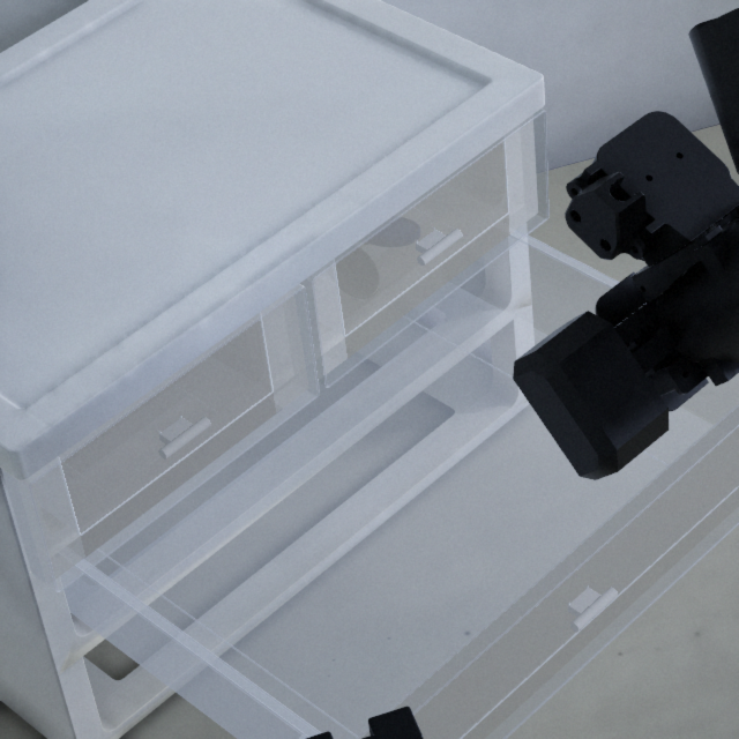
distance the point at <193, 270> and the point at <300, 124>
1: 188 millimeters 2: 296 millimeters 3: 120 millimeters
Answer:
3
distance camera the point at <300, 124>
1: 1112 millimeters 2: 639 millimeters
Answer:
1
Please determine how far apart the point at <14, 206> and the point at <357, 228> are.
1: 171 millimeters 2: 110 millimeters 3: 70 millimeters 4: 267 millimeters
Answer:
1
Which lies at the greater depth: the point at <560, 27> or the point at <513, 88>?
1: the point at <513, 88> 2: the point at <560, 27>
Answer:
2
